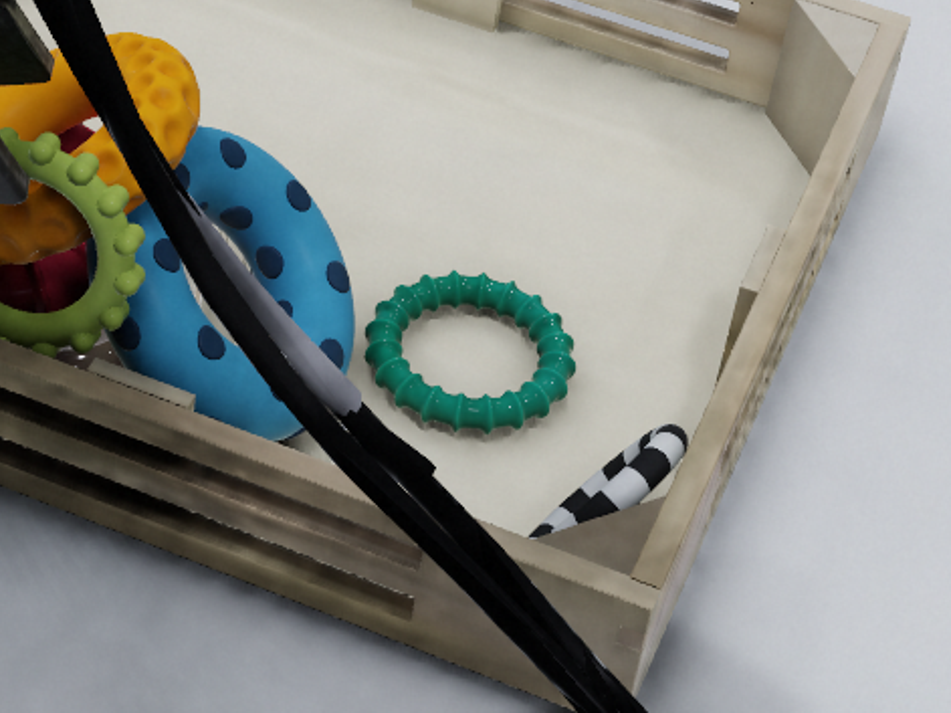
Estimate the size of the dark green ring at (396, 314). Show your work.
Physical size: about 6.2 cm
Edge pixels: (369, 345), (573, 359)
Size in pixels = sqrt((573 - 369)^2 + (359 - 345)^2) = 204 px
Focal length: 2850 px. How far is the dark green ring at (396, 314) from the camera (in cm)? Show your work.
Distance from the camera = focal length * physical size / size in pixels = 2850 * 6.2 / 204 = 86.6 cm
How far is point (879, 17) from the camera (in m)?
0.936
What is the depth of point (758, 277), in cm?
83.3
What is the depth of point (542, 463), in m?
0.840
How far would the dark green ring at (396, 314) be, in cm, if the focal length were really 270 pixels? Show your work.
Distance from the camera = focal length * physical size / size in pixels = 270 * 6.2 / 204 = 8.2 cm
